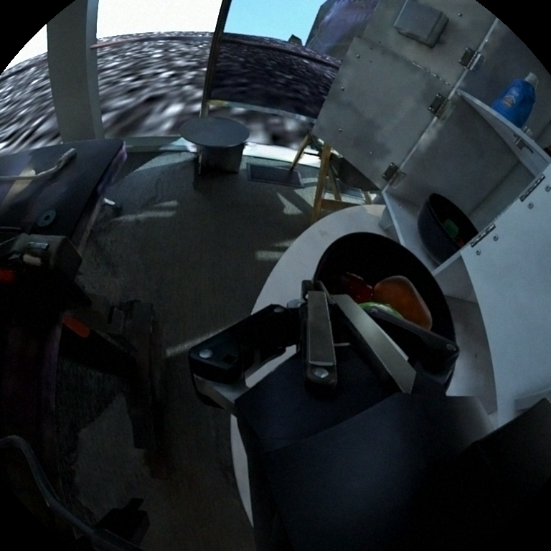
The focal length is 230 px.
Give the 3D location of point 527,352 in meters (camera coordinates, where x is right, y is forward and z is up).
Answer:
(0.254, 0.127, -0.078)

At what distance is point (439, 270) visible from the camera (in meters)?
0.294

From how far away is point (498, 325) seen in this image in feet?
0.571

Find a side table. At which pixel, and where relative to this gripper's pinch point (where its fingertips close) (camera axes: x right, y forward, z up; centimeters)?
(219,155), offset (-41.4, 128.5, 84.9)

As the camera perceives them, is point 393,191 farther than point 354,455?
Yes

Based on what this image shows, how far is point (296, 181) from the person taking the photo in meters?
1.738

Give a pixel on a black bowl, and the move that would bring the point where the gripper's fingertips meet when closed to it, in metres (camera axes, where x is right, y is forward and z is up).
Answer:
(424, 226), offset (0.249, 0.195, 0.103)

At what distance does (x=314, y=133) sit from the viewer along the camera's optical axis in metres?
0.538

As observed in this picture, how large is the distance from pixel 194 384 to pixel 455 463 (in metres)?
0.097

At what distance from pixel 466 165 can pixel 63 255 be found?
650 millimetres

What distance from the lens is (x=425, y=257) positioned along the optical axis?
38.6 cm

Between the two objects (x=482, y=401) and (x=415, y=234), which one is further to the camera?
(x=415, y=234)

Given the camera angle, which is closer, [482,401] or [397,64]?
[482,401]

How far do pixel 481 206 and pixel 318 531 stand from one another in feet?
2.318

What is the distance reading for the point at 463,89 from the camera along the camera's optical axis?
0.739ft

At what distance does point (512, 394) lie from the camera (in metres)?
0.129

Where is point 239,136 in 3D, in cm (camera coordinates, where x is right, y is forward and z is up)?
(-21.9, 126.3, 85.7)

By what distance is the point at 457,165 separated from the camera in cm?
36.6

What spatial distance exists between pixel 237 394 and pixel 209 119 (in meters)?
1.715
